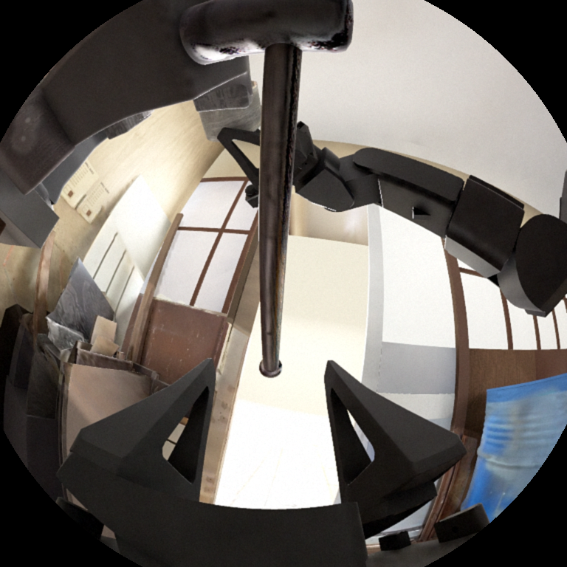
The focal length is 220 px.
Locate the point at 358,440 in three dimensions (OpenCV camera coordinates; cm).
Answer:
(3.4, 7.1, 7.7)

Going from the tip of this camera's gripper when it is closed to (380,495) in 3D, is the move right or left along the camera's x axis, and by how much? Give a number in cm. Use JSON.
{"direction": "right", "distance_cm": 3.5}

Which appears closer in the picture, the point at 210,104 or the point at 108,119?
the point at 108,119

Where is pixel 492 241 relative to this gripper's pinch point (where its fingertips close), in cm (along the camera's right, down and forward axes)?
(21.4, -8.6, 3.7)

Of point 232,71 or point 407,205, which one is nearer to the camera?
point 232,71

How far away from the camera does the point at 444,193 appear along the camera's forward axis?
6.99 inches

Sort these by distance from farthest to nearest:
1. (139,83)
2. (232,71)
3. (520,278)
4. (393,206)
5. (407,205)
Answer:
(393,206), (407,205), (520,278), (232,71), (139,83)

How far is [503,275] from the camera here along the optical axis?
0.165 metres

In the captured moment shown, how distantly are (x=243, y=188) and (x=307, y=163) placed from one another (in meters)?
1.314

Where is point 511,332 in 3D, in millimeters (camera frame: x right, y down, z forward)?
(1385, 299, 779)

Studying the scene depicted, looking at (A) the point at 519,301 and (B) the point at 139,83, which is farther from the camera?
(A) the point at 519,301

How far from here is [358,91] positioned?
114.4 cm

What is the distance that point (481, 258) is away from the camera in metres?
0.160

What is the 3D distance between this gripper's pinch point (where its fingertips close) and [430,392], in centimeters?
105.0

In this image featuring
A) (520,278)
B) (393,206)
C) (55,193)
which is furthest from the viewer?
(393,206)

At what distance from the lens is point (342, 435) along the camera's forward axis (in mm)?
79

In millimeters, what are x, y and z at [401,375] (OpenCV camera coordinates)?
(530, 411, 817)

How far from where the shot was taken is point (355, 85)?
1099 millimetres

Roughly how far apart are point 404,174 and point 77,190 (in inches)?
42.64

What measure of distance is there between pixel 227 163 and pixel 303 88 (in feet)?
2.912

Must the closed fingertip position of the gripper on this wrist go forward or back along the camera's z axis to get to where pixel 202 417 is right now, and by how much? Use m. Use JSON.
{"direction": "back", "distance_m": 0.024}

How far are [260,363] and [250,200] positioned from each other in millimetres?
235

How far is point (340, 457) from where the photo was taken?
0.235ft

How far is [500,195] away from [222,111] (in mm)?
302

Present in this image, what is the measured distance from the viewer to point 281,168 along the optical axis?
6.5 cm

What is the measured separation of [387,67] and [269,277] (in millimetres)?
1900

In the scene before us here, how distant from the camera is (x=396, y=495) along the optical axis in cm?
3.6
